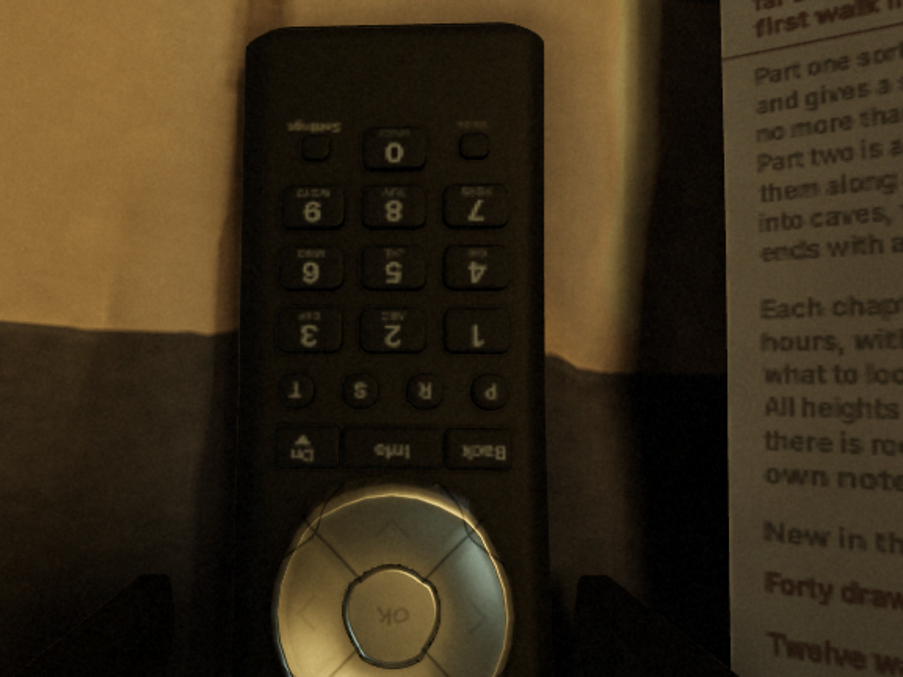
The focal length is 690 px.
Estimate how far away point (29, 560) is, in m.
0.107
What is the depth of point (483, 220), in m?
0.105
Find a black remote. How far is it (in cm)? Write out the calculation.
Location: (409, 439)
Edge pixels: (238, 349), (545, 349)
Size in pixels = 545 - 238 = 307 px
True size ≈ 4.7 cm
Distance = focal length * true size / size in pixels = 690 * 4.7 / 307 = 10.6 cm
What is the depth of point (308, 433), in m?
0.102
